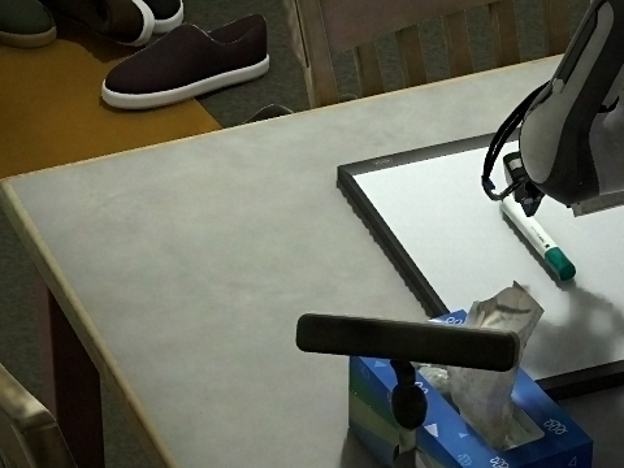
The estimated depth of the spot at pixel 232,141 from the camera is 10.3 ft.
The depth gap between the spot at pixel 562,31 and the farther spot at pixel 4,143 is 3.9 ft.
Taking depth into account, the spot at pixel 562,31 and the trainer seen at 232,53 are 4.5 ft apart.
